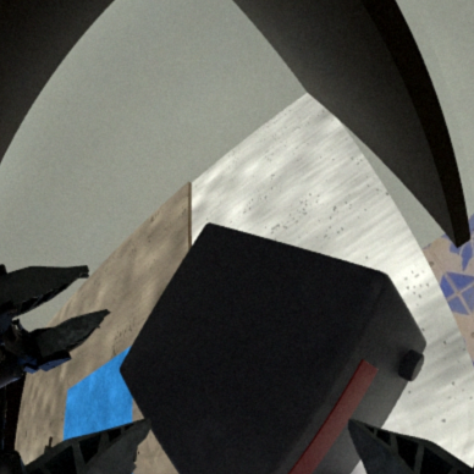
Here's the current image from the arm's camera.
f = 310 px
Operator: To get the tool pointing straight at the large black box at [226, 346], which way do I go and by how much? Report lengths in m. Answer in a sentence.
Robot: Before approaching the large black box at [226, 346], the arm must first move 0.016 m to the left and 0.010 m up.
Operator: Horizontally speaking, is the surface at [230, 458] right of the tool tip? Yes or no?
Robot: No
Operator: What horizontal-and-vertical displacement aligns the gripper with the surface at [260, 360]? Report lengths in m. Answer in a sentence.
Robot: For the TCP to aim directly at the surface at [260, 360], the required in-plane correction is 0.005 m to the right and 0.009 m up.
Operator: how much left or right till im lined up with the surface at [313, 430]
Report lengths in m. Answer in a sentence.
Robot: With respect to the gripper tips, the lateral displacement of the surface at [313, 430] is 0.032 m to the right.
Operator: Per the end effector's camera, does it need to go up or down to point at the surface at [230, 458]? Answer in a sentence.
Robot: For the jaws to point directly at the surface at [230, 458], the camera frame direction is down.
